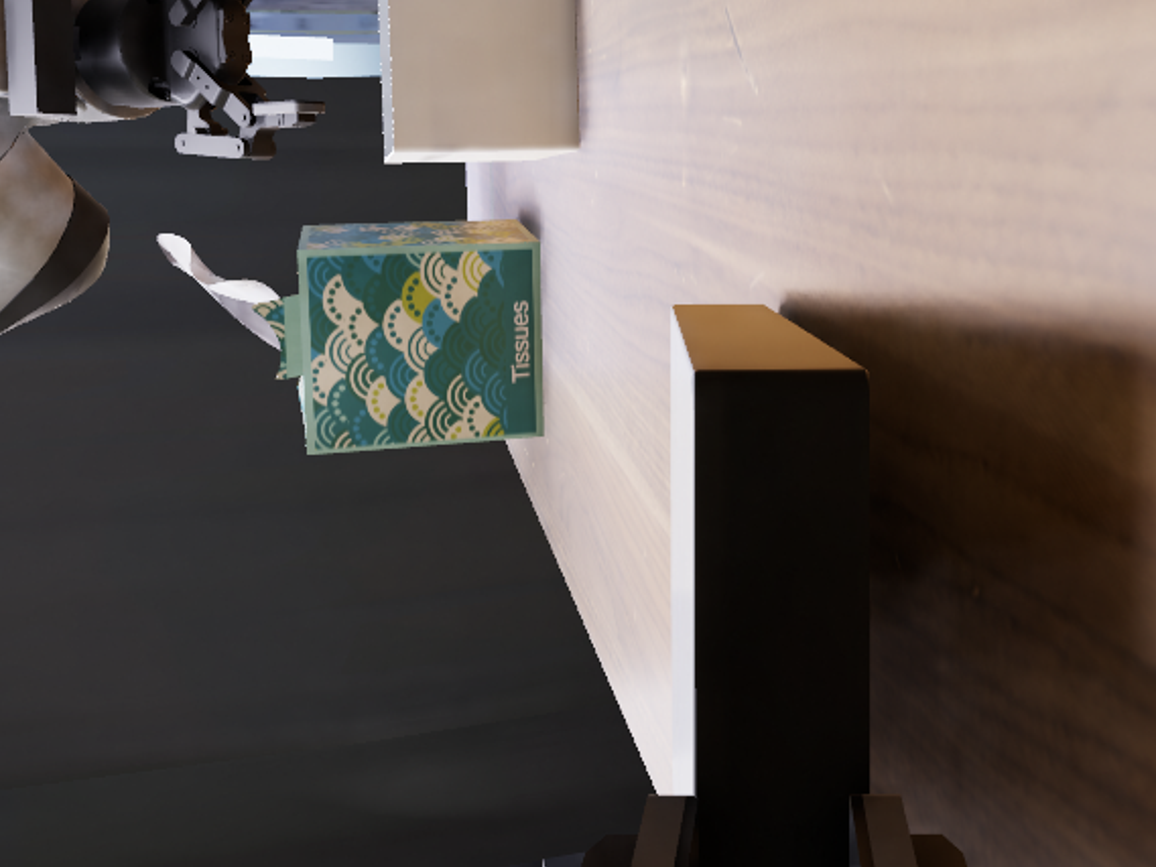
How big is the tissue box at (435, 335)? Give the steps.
Real size: about 13.9 cm
Edge pixels: (278, 340), (542, 332)
Apparent size = sqrt((542 - 278)^2 + (340 - 332)^2) = 264 px
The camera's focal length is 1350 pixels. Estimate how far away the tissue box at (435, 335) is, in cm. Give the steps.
Distance = focal length * real size / apparent size = 1350 * 13.9 / 264 = 71.1 cm
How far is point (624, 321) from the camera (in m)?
0.527
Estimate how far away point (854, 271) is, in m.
0.284
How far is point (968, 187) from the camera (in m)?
0.230
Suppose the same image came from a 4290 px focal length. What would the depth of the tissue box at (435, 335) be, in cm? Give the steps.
Distance = focal length * real size / apparent size = 4290 * 13.9 / 264 = 225.9 cm
